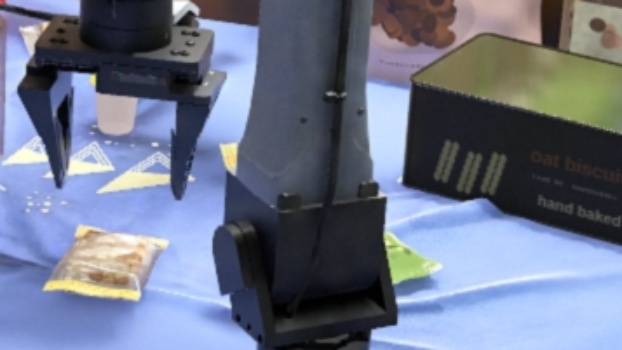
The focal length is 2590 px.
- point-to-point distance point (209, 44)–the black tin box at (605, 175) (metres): 0.31
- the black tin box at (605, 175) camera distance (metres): 1.74
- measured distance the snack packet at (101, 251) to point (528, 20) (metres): 0.47
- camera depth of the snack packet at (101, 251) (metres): 1.65
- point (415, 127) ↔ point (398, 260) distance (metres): 0.16
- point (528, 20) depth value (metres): 1.97
